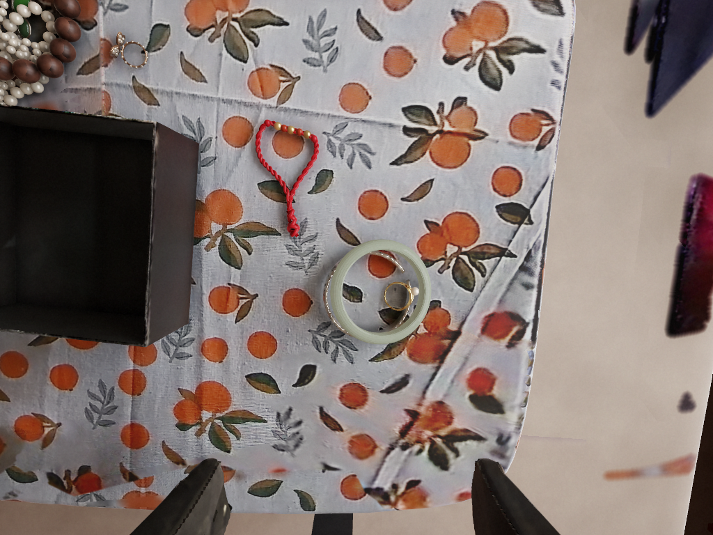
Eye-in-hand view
Give me the side offset to the white pearl necklace at 26,42, measured from the fingertips.

left by 218 millimeters

displacement to the brown wooden bead bracelet at 63,52, fingertip origin, gripper axes

left by 193 millimeters, up by 109 millimeters, forward by 226 millimeters

Would the gripper have to move left or right to meet the red string bracelet at 269,122?

left

What planar move lines the claw up with the spot at 179,218, no forward motion?

left by 115 millimeters, up by 9 millimeters

Looking at this frame, how far are the fingertips from the green jade bangle at 356,330?

about 168 millimeters

How far forward is the spot at 179,218, measured from the fingertips along where the gripper points?

about 181 millimeters

